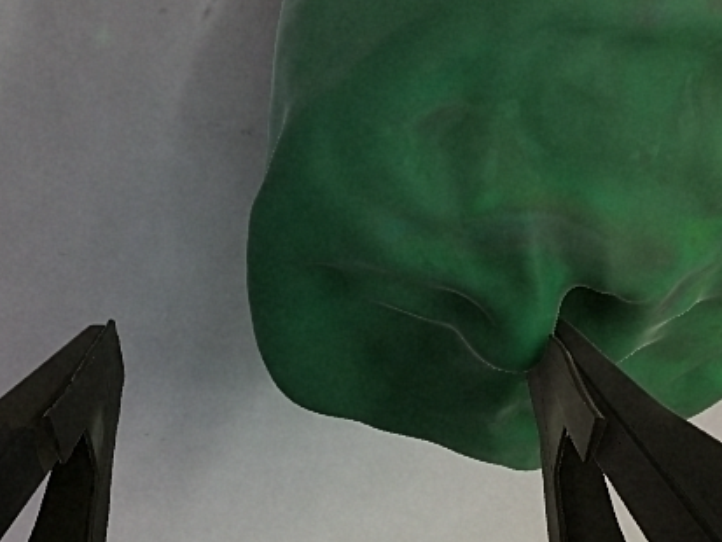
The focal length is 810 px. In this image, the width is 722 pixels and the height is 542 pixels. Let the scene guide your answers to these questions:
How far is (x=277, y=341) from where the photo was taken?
15.7 centimetres

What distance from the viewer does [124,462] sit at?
38.4cm

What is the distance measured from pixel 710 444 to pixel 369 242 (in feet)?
0.194

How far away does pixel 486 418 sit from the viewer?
164mm

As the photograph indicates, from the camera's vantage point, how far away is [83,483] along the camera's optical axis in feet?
0.408

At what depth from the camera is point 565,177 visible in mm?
126

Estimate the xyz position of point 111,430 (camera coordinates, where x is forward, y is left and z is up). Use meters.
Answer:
(0.133, 0.042, -0.027)

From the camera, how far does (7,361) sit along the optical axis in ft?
1.091

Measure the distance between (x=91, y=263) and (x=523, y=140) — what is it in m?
0.215

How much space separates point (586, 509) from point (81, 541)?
0.077 m

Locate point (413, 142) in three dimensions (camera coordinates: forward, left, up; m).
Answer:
(0.124, -0.008, 0.020)

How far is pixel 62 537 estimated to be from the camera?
0.120m

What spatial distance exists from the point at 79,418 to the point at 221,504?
0.314m

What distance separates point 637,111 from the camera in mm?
120

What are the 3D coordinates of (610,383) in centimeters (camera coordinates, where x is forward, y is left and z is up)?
(11.1, -3.4, -1.5)

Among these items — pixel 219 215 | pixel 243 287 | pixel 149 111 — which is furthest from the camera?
pixel 243 287

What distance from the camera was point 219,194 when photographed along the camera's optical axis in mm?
279

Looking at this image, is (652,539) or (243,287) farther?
(243,287)

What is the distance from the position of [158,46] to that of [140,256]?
0.280 feet

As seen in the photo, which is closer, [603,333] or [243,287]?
[603,333]

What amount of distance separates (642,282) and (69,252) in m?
0.226

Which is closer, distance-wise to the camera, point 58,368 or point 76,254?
point 58,368

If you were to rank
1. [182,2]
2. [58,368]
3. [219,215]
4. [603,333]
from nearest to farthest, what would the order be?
[58,368] < [603,333] < [182,2] < [219,215]
